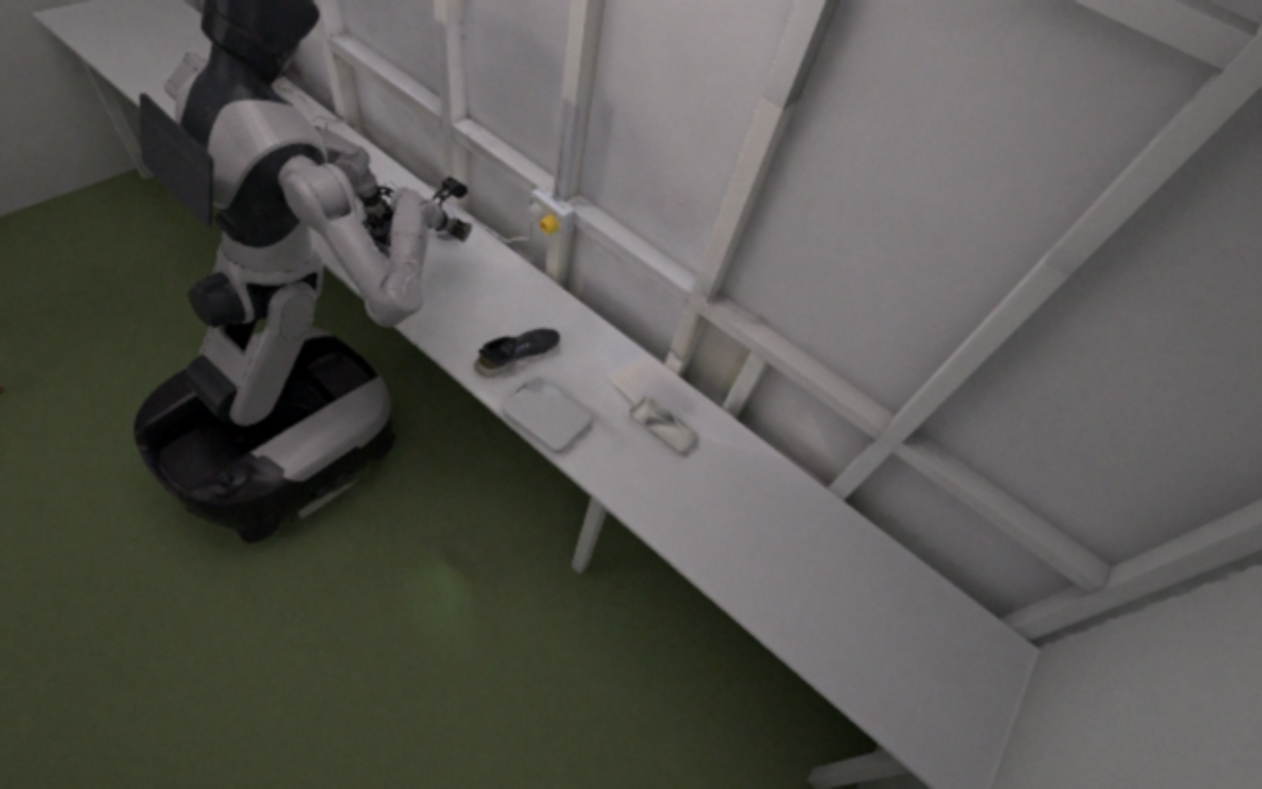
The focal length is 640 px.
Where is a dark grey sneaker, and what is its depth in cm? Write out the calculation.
Pixel: (509, 352)
Edge pixels: (473, 367), (557, 333)
Span in the image = sqrt((557 - 473)**2 + (367 - 333)**2) = 91 px
Actual span ~ 27.5 cm
Depth = focal length * actual span / span in the image = 640 * 27.5 / 91 = 193.4 cm
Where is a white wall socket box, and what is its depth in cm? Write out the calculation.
Pixel: (564, 221)
Edge pixels: (531, 191), (573, 228)
Span in the image = sqrt((573 - 531)**2 + (228 - 191)**2) = 56 px
Actual span ~ 16.3 cm
Depth = focal length * actual span / span in the image = 640 * 16.3 / 56 = 186.3 cm
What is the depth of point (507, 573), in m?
2.300
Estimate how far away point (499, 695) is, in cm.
206.7
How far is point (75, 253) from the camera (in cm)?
276.3
